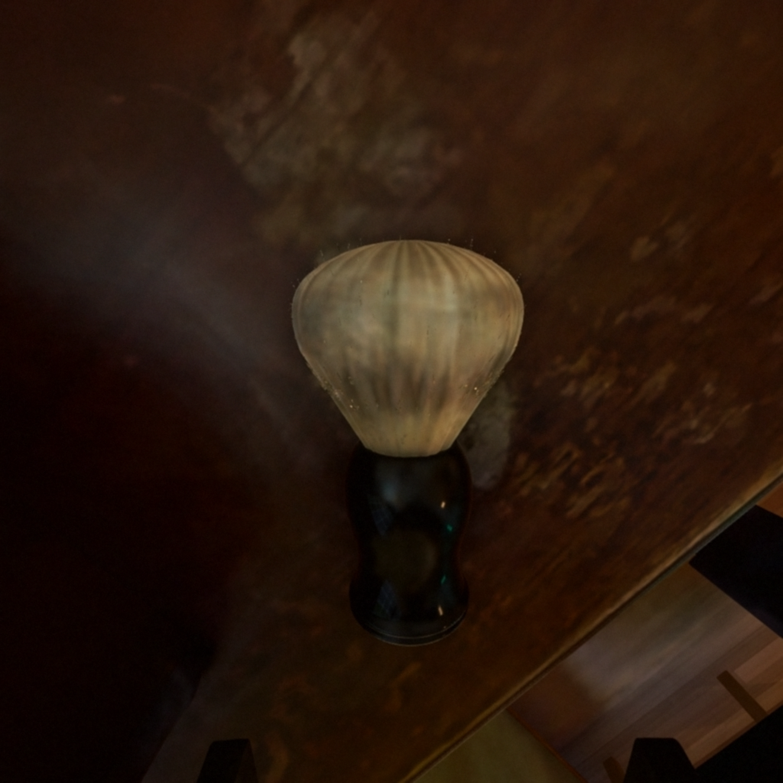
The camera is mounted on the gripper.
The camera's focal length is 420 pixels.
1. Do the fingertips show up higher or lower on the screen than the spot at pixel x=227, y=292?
lower
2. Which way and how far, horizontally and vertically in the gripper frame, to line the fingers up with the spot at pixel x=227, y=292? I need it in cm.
6.1 cm left / 8.2 cm up
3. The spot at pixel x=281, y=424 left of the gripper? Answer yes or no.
yes
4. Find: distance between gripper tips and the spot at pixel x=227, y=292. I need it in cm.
12.5 cm
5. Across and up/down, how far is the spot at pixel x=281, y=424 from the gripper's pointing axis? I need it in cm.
4.6 cm left / 4.0 cm up
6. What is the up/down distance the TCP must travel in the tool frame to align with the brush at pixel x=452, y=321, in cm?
8.3 cm up
